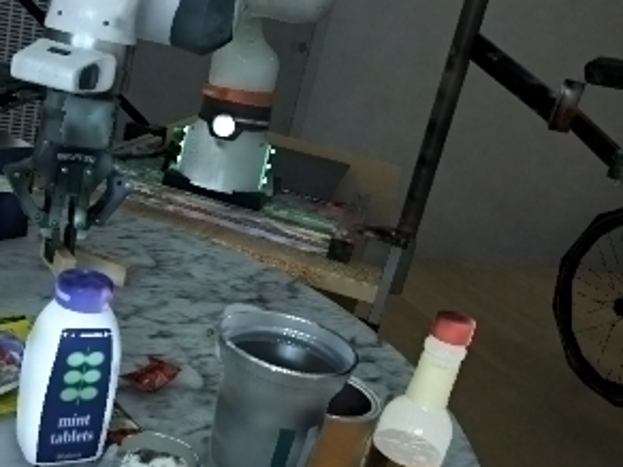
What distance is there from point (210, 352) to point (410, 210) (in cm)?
60.2

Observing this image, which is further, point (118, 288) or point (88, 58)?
point (118, 288)

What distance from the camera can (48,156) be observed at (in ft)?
2.378

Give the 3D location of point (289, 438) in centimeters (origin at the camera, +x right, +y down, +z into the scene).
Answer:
(-1.5, 13.3, 49.6)

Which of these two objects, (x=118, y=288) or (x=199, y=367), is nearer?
(x=199, y=367)

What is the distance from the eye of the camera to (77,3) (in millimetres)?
678

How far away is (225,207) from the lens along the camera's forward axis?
1.266m

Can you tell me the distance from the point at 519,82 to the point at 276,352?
75.6 centimetres

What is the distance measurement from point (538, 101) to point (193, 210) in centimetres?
54.7

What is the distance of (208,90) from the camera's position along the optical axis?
4.147ft

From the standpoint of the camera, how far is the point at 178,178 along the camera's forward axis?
129.0cm

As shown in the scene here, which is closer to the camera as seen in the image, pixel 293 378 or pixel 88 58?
pixel 293 378

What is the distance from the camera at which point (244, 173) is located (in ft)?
4.234

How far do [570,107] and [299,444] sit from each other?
0.784 m

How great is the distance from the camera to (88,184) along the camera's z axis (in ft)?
2.462

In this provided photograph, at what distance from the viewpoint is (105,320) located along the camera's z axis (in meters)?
0.495

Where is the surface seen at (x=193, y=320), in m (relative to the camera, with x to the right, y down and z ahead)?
(-0.128, 0.094, 0.814)

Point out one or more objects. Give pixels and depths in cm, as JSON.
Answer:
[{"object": "grey cup", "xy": [284, 429], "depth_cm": 49.3}, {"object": "white bottle", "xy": [65, 401], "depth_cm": 49.5}]
